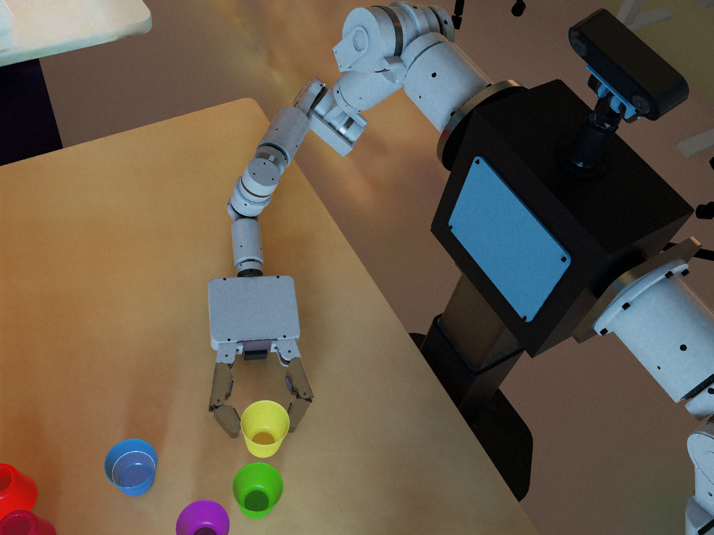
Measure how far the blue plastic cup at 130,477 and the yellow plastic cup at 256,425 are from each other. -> 0.7 feet.
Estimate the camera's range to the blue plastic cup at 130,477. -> 3.7 feet.
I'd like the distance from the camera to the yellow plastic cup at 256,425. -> 4.0 feet.
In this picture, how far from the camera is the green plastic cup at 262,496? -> 3.9 feet.
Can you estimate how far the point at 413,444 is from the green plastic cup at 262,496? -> 0.9 feet.
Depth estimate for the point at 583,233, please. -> 3.0 feet.
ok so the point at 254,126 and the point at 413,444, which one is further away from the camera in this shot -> The point at 254,126.
